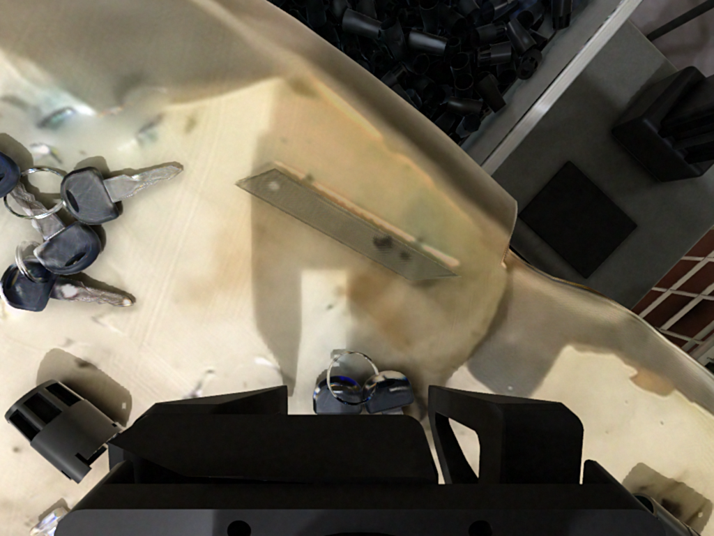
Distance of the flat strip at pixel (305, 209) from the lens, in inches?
Maybe 6.2 inches.
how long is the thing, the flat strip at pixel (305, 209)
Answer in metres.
Probably 0.096 metres.
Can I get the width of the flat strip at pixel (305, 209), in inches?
My estimate is 0.5 inches.
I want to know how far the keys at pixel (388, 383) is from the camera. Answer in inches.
I'd say 6.5 inches.
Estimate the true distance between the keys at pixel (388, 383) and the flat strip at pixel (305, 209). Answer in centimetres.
My estimate is 8.9 centimetres.
